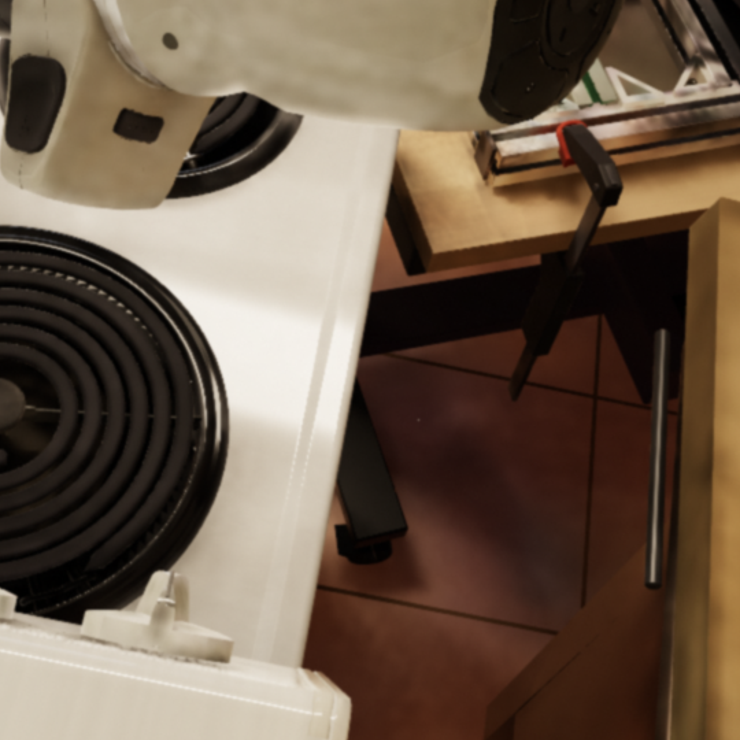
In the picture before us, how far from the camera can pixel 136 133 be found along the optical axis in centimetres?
41.6

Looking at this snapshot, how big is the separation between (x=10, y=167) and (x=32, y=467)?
0.254m

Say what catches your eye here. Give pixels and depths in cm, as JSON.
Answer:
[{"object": "stove knob", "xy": [163, 589], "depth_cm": 40.2}]

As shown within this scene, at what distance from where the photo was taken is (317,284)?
72.3 cm

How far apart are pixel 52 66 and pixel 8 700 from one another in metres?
0.191

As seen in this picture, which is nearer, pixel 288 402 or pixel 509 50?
pixel 509 50

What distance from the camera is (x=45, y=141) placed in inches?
15.57

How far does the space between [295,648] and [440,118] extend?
33.6cm

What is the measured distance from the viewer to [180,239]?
724 millimetres

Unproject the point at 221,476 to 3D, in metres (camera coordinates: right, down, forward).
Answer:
(-0.077, 0.055, 0.652)

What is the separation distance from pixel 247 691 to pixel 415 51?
18.1 cm

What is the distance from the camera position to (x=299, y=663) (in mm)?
606

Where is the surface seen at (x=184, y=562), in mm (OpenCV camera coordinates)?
(-93, 96, 626)

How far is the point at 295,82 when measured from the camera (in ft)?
1.171

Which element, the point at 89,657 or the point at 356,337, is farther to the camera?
the point at 356,337

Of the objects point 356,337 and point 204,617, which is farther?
point 356,337

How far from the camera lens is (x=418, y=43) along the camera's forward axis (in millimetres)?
325

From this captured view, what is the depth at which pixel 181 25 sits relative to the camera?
370 millimetres
